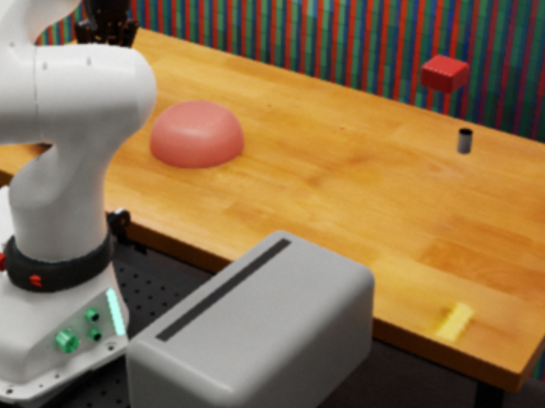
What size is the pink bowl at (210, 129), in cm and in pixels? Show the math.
Physical span: about 15.9 cm
Opposite edges: (150, 134), (242, 134)
Span in the image = 242 - 150 = 92 px
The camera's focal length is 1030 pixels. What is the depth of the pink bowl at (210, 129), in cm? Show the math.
Depth = focal length * physical span / span in the image = 1030 * 15.9 / 92 = 178.0 cm
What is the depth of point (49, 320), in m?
1.224
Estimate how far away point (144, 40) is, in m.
2.204
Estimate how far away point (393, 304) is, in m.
1.466
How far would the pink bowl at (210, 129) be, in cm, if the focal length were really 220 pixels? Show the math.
Depth = focal length * physical span / span in the image = 220 * 15.9 / 92 = 38.0 cm
